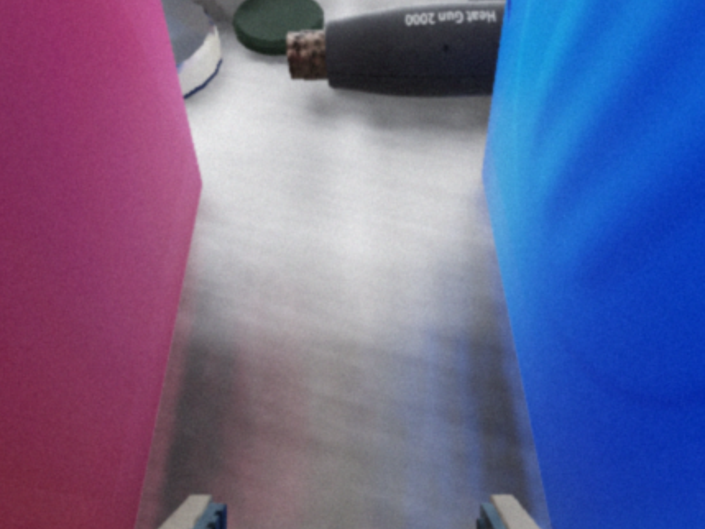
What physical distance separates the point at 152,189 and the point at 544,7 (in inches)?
8.63

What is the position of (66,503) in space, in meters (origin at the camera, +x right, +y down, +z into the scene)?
(-0.110, 0.092, 0.187)

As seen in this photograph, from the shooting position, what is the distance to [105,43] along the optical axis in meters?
0.222

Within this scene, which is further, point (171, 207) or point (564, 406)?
point (171, 207)

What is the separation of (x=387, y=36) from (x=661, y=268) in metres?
0.278

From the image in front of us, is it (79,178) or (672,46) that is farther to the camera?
(79,178)

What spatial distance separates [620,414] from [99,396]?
0.209 meters

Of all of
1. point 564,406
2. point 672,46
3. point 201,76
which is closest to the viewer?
point 672,46

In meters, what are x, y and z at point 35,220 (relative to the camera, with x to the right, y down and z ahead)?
(-0.111, -0.015, 0.173)

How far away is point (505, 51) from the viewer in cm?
28.8

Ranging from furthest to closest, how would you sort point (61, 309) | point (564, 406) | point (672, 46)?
point (564, 406) > point (61, 309) > point (672, 46)

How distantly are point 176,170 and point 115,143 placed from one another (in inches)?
2.91

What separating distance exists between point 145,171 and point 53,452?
0.143 m

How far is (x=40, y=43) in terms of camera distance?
0.582 ft

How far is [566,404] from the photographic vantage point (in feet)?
0.703

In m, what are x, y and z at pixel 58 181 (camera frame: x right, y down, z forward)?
(-0.111, -0.031, 0.186)

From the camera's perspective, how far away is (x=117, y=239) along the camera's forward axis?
22.9 centimetres

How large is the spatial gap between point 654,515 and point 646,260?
0.266ft

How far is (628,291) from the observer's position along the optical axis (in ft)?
0.532

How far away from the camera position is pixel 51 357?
0.592 feet

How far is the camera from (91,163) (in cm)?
20.9

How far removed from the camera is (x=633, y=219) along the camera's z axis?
15.8cm

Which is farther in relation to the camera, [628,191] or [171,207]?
[171,207]
